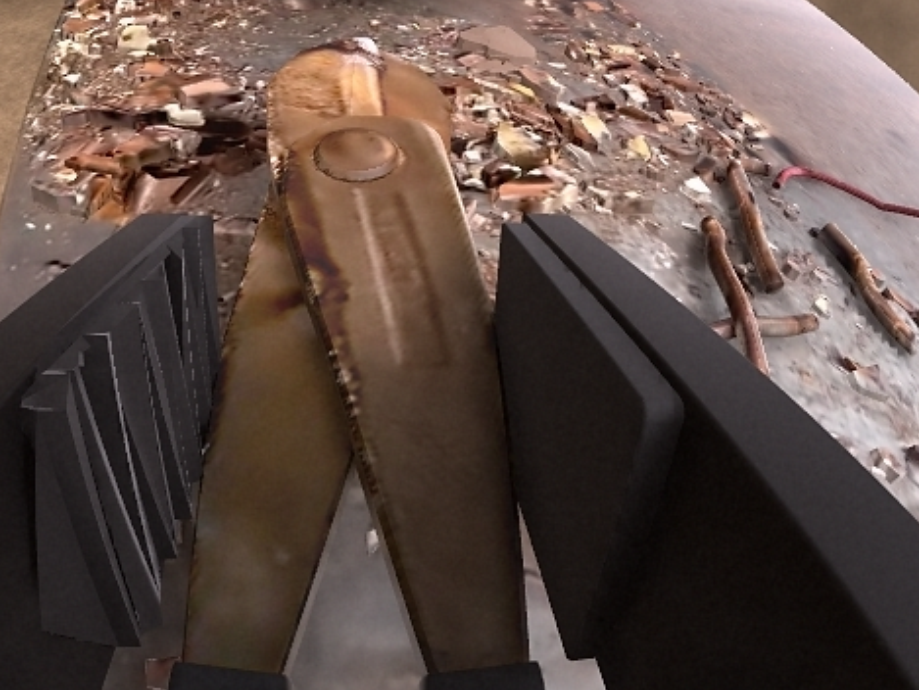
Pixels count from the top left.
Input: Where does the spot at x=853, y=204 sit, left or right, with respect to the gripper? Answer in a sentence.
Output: For alignment with the spot at x=853, y=204, the direction of travel is right.
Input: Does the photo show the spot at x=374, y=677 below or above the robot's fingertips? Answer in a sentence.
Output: The spot at x=374, y=677 appears below the robot's fingertips in the photo.
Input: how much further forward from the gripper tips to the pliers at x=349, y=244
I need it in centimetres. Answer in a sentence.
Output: Depth-wise, along the approach, the pliers lie in front of the fingers by 1.0 cm.
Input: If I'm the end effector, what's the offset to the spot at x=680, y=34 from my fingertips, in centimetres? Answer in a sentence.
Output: The arm brings its fingertips to the spot at x=680, y=34 by translating the gripper 16.6 cm right, 5.7 cm up and 23.1 cm forward.
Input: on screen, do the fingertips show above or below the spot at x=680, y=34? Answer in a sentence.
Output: The fingertips appear below the spot at x=680, y=34 in the image.
